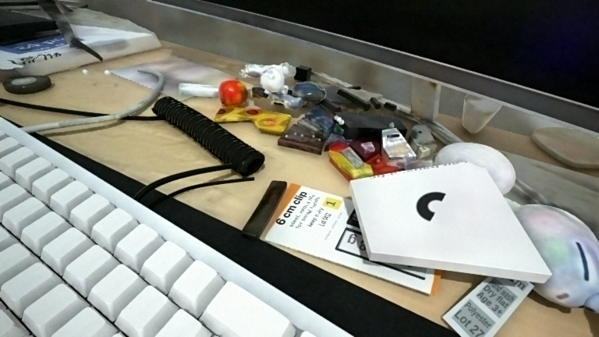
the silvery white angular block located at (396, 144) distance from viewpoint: 0.293 meters
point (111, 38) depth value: 0.469 meters
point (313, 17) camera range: 0.288 meters
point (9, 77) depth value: 0.357 meters
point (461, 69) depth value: 0.223 meters
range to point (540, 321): 0.180 meters
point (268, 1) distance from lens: 0.312 meters
